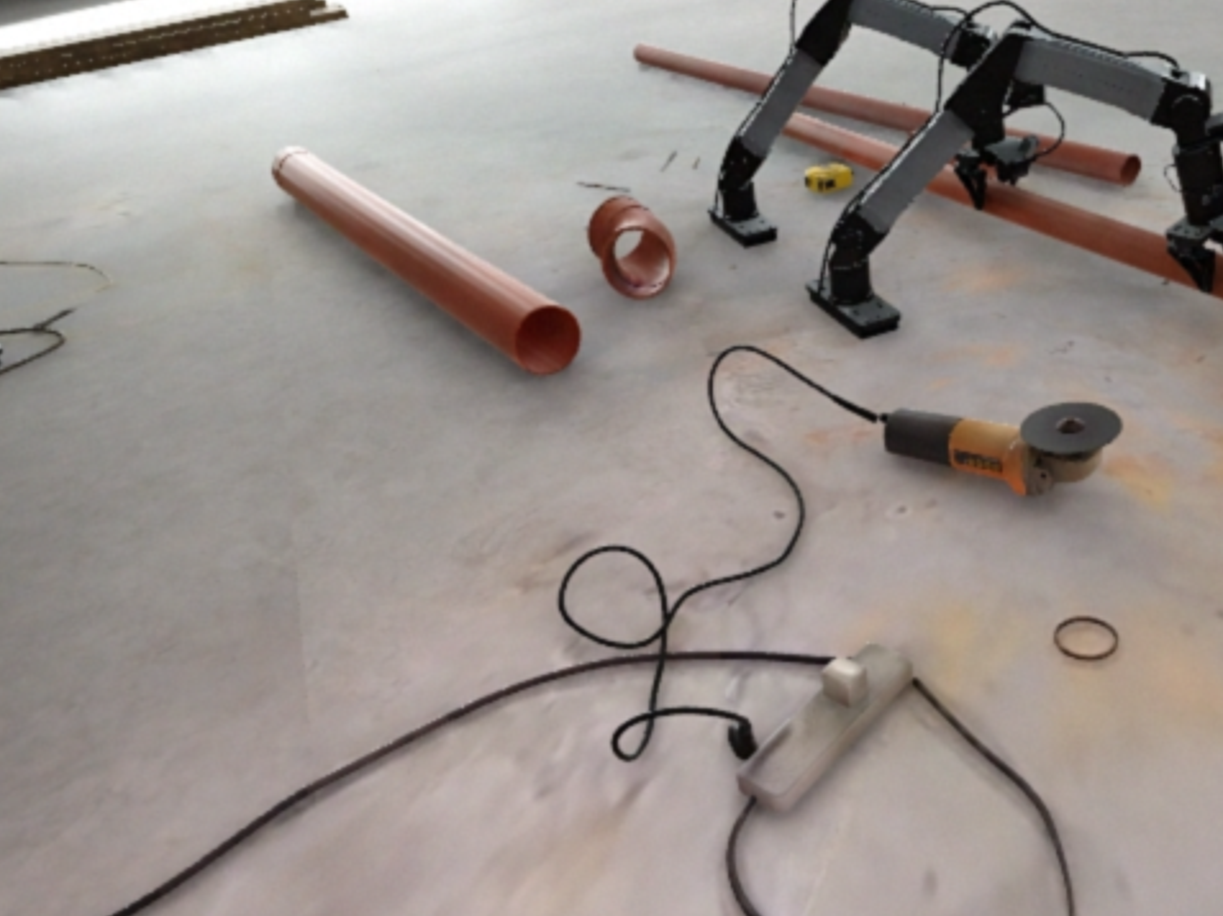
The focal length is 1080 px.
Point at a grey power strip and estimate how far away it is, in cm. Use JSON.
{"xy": [829, 732], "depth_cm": 92.6}
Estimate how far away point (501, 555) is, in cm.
124.3
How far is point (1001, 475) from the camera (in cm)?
121.2
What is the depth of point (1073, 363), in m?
1.457
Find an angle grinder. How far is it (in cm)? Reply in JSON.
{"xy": [1057, 434], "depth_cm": 113.9}
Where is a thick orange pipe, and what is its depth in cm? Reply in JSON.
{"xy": [465, 280], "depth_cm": 169.9}
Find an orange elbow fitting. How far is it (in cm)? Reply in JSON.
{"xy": [634, 275], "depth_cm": 187.5}
